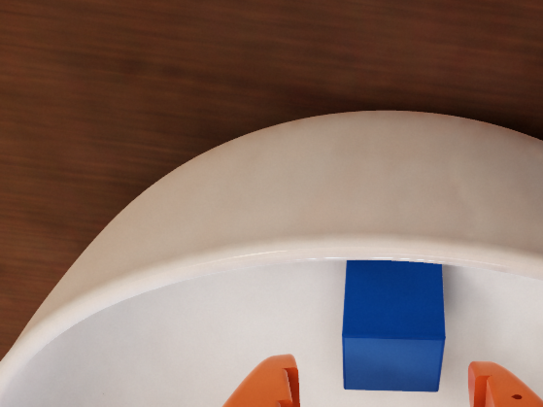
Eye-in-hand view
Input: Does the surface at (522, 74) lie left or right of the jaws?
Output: right
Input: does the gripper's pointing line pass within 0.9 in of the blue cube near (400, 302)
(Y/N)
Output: Y
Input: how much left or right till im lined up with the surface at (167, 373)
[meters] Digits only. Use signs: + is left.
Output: 0.05
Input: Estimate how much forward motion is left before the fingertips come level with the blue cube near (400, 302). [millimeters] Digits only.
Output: 8
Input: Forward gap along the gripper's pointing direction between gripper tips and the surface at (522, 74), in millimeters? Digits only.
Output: 13
